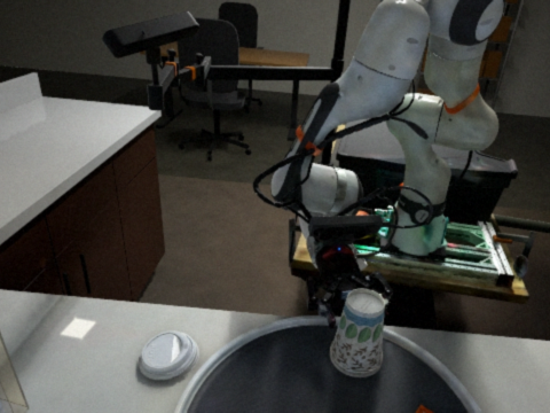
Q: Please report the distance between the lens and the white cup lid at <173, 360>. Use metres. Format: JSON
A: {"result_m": 0.70}
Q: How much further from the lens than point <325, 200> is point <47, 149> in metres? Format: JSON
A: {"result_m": 0.69}
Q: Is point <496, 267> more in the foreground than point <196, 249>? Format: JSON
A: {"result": true}
